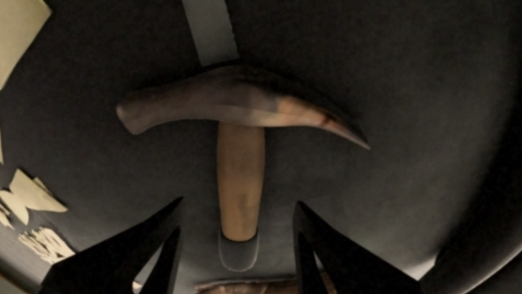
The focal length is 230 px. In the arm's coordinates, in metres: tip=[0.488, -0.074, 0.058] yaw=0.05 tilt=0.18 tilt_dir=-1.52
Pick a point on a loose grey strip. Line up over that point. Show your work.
Loose grey strip: at (207, 29)
Spot straight below the gripper: (241, 189)
Offset right in the picture: about -0.016 m
Offset up in the picture: about 0.081 m
Picture right, in the arm's axes = (cos(yaw), sin(yaw)) = (cos(0.05), sin(0.05)) = (0.999, 0.050)
Picture up, in the arm's axes = (-sin(yaw), cos(yaw)) = (-0.050, 0.999)
Move = offset right * picture right + offset up * picture up = -0.016 * (0.999, 0.050) + 0.081 * (-0.050, 0.999) = (-0.020, 0.080) m
Target = tip + move = (0.488, -0.074) + (-0.020, 0.080) = (0.468, 0.006) m
Distance to move = sqrt((-0.020)^2 + 0.080^2) = 0.082 m
Lined up to begin with (within 0.02 m)? 0.082 >= 0.02, so no
